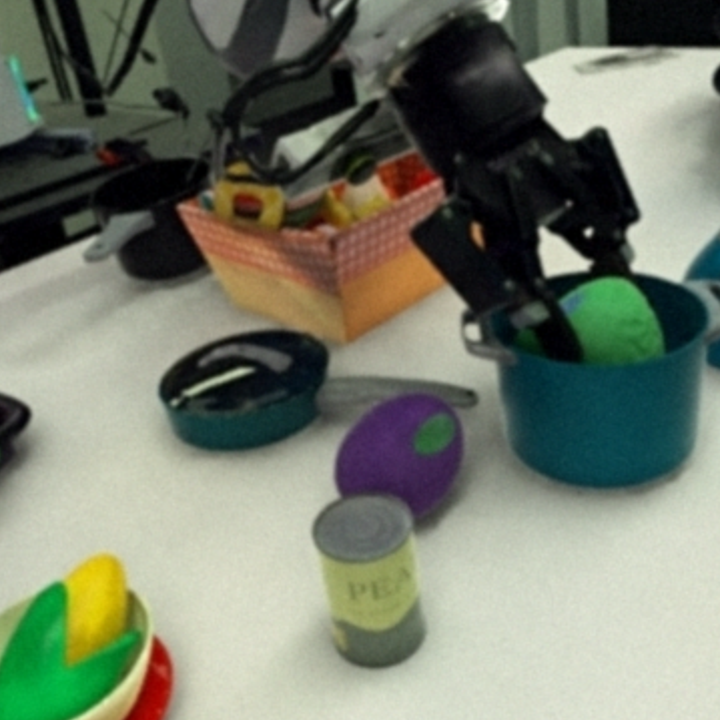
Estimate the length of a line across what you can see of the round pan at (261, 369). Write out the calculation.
Real size ~ 11.0 cm
Opposite edges: (162, 389), (328, 356)
Size in pixels = sqrt((328 - 162)**2 + (389 - 356)**2) = 169 px
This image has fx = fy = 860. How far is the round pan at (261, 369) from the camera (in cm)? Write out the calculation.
Distance from the camera = focal length * real size / size in pixels = 860 * 11.0 / 169 = 56.0 cm
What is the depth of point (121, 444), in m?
0.562
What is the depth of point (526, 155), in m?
0.455
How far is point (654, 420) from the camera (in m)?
0.429
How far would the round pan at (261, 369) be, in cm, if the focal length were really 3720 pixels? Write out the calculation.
Distance from the camera = focal length * real size / size in pixels = 3720 * 11.0 / 169 = 242.1 cm
